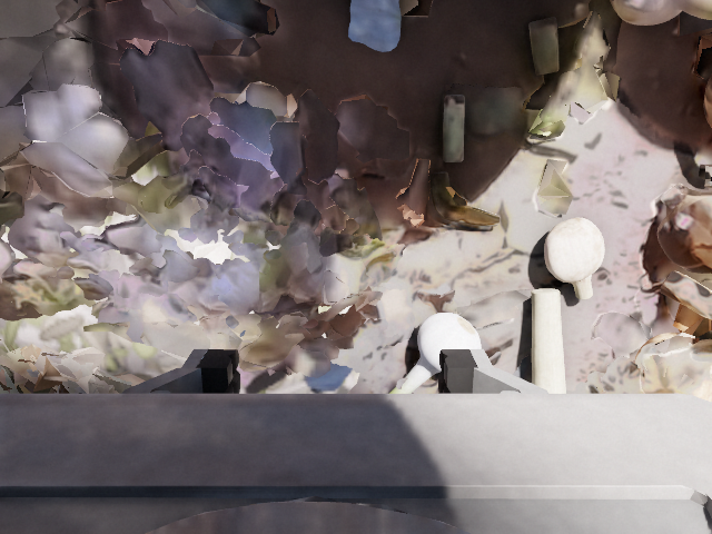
Q1. What's the left-right, up-down, front-back correction to get the jaws on the cut stalk seen at 453,137?
A1. right: 0.072 m, up: 0.066 m and forward: 0.211 m

Q2. Relative to the gripper, how far over to the left or right is the white garlic bulb seen at 564,257?
A2. right: 0.151 m

Q3. Current distance from fingertips to the stalk cutting seen at 547,65?
A3. 0.272 m

Q4. how much further forward from the gripper tips to the white garlic bulb seen at 564,257
A4. 0.198 m

